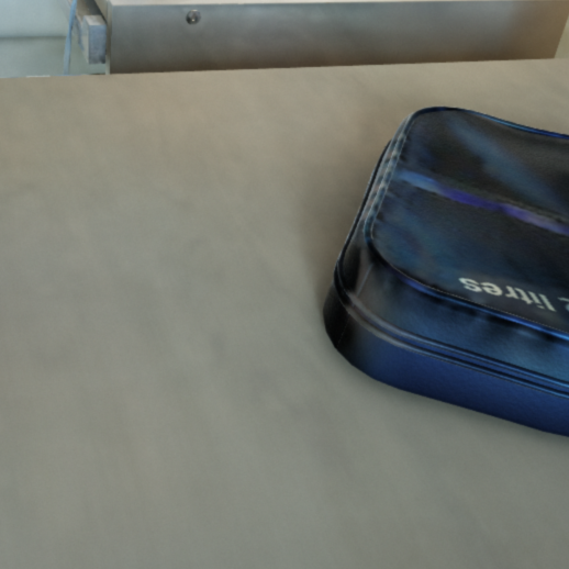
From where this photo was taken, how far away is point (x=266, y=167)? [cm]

approx. 52.8 cm

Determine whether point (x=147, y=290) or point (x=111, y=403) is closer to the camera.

point (x=111, y=403)

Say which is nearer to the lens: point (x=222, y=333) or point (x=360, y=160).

point (x=222, y=333)

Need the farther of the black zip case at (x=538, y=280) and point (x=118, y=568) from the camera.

the black zip case at (x=538, y=280)

